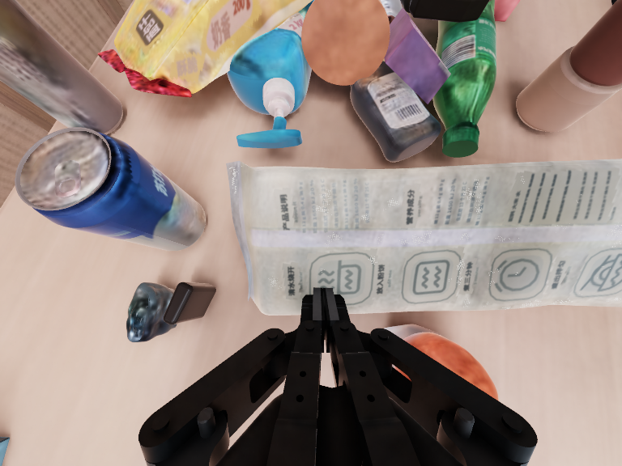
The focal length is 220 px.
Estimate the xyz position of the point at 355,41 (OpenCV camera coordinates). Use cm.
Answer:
(4.3, -18.2, 20.8)

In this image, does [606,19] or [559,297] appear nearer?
[559,297]

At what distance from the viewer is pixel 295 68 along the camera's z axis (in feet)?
0.717

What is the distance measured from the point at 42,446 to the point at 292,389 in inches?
11.32

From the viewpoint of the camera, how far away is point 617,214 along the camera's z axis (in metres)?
0.134

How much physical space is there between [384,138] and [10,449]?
0.448m

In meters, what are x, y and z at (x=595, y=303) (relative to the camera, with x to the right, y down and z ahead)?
(0.203, 0.051, 0.157)

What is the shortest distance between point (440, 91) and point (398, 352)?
27.3 centimetres

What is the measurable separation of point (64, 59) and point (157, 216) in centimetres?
20.0

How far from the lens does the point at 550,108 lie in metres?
0.239

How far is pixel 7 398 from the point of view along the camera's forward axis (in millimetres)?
201

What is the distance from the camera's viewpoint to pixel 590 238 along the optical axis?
5.46 inches

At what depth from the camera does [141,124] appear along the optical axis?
0.277 meters

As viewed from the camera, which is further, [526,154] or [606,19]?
[526,154]

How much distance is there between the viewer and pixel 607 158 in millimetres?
257

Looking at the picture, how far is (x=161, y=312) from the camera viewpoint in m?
0.192

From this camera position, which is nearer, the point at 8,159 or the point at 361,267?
the point at 361,267
